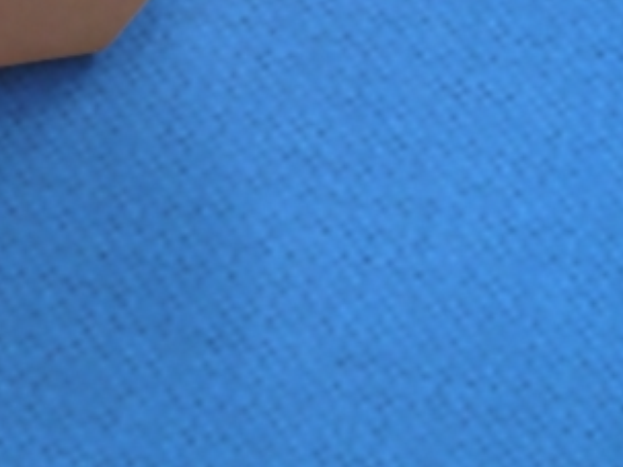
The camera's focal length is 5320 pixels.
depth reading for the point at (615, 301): 49.2 centimeters.
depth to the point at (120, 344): 48.6 centimeters.
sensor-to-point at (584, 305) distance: 49.1 centimeters.
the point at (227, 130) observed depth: 50.1 centimeters.
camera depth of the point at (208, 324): 48.8 centimeters.
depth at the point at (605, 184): 50.0 centimeters.
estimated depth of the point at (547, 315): 49.1 centimeters.
